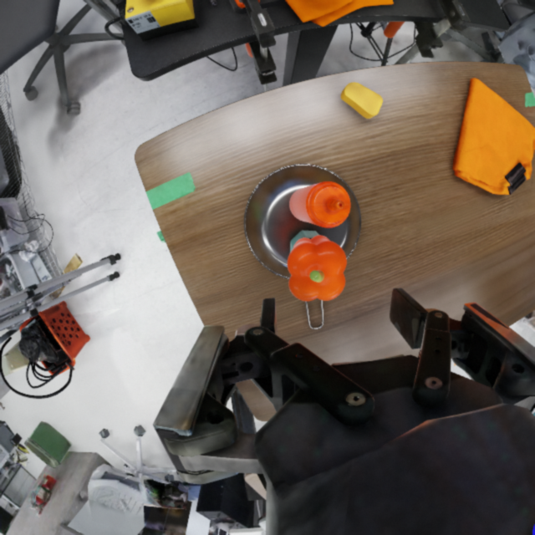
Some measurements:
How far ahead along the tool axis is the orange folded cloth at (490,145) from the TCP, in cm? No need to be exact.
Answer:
~14 centimetres
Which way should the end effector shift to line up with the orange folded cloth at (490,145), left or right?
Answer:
right
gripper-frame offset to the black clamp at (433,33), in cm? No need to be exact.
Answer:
20 centimetres to the right / 33 centimetres up / 17 centimetres forward
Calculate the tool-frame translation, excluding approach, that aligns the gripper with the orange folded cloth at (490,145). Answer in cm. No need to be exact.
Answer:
25 centimetres to the right / 15 centimetres up
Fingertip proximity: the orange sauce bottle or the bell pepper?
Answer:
the bell pepper
